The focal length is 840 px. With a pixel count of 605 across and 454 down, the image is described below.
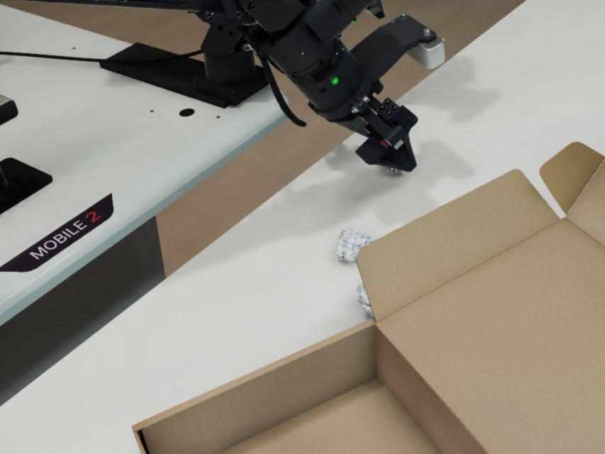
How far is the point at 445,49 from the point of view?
271.8 centimetres

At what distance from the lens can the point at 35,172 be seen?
941 millimetres

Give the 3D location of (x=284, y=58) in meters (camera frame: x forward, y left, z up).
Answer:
(0.722, 0.015, 0.145)

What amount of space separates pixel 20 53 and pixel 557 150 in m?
0.736

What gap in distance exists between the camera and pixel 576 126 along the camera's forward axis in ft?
2.977

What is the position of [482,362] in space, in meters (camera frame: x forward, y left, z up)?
(0.567, -0.122, -0.092)

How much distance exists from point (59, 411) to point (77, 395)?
0.74 inches

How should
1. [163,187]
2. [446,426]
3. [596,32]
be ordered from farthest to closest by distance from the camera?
[596,32] → [163,187] → [446,426]

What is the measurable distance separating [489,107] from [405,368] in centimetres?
45.9

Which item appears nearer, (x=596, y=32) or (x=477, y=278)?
(x=477, y=278)

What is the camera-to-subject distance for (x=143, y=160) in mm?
945

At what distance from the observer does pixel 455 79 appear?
1.019 meters

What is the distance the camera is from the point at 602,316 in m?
0.574

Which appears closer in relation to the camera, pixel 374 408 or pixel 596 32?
pixel 374 408

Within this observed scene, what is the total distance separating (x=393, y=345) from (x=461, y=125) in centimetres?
40.7

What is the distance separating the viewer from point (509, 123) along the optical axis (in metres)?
0.927

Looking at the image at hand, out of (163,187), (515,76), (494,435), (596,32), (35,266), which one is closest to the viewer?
(494,435)

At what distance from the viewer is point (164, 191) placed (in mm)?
911

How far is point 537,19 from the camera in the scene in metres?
1.126

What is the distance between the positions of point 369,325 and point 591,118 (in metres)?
0.447

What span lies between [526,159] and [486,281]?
0.287 meters

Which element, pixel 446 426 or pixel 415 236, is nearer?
pixel 446 426

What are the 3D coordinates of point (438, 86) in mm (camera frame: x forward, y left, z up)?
(1008, -164, 169)
